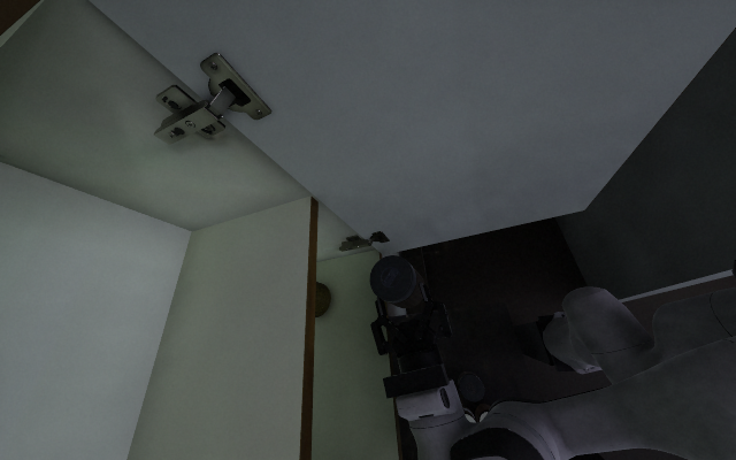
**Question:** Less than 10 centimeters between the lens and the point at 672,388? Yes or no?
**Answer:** No

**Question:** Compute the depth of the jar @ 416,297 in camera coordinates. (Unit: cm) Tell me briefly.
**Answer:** I'd estimate 47.8 centimeters.

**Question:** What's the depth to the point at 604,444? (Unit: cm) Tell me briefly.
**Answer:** It's about 30.9 centimeters away.

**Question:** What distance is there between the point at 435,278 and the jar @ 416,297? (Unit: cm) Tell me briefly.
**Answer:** About 159.2 centimeters, straight-line.

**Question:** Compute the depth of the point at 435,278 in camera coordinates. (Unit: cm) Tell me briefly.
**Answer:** Depth: 197.7 centimeters.

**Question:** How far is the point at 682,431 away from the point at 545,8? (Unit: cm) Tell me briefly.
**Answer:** Best guess: 40.6 centimeters.

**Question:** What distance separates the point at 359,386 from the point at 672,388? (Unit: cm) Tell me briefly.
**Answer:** Roughly 46.2 centimeters in a straight line.

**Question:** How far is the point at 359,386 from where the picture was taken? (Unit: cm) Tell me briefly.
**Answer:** I'd say 51.3 centimeters.

